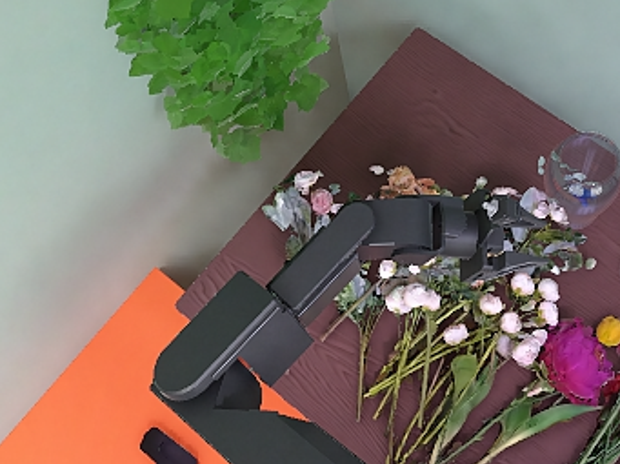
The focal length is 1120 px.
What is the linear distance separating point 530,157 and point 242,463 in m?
0.788

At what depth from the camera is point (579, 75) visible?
1.617 m

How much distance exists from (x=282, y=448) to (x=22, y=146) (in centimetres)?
62.3

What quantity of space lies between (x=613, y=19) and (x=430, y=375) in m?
0.561

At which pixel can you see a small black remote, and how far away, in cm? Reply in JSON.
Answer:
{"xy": [179, 461], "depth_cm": 199.4}

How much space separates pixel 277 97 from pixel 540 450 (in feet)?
2.122

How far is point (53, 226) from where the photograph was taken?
5.658ft

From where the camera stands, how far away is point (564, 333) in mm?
1568

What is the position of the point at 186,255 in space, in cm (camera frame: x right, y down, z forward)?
(-24.8, 4.7, 223.0)

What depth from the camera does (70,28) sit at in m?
1.444

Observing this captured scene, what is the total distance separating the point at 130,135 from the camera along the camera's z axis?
1.745 meters

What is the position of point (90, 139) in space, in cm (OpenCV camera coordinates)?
(-32.7, -13.8, 165.4)

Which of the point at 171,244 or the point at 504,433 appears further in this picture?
the point at 171,244

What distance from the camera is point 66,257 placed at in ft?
5.975

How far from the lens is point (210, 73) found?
4.835 feet

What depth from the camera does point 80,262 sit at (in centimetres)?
187.5
